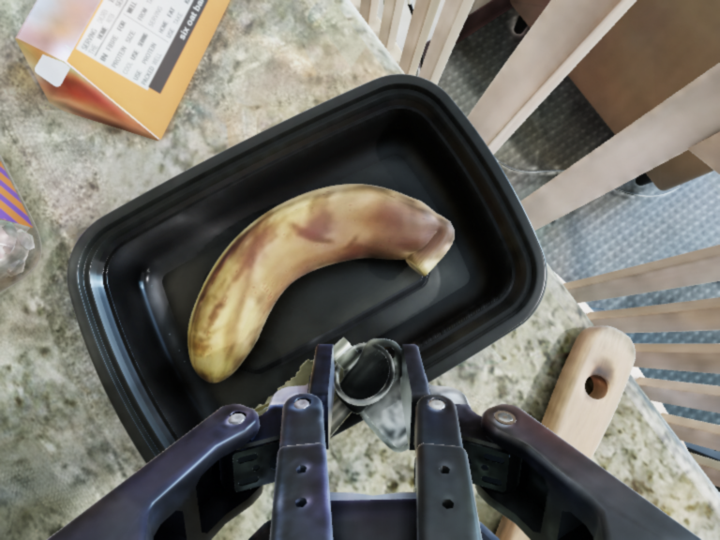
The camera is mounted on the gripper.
From the camera, how far is the banana near (301, 240)? In millimetres, please. Format: JSON
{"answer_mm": 208}
Pick the farther one: the wooden chair near (625, 152) or the wooden spoon near (617, 361). Format: JSON
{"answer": "wooden chair"}
I need the actual distance from the banana near (301, 240) to the wooden spoon near (617, 361), not the on-screen one. In millimetres, please. Format: JSON
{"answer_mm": 187}
Is the gap between the camera and the spot at pixel (37, 268) smaller than 200 millimetres? Format: JSON
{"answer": false}
Nearer to camera: the spot at pixel (338, 208), or the spot at pixel (547, 526)? Format: JSON
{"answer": "spot at pixel (547, 526)"}
Give the depth of the spot at pixel (353, 285) relative to the camera. In millimetres, please. Format: JSON
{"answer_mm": 237}
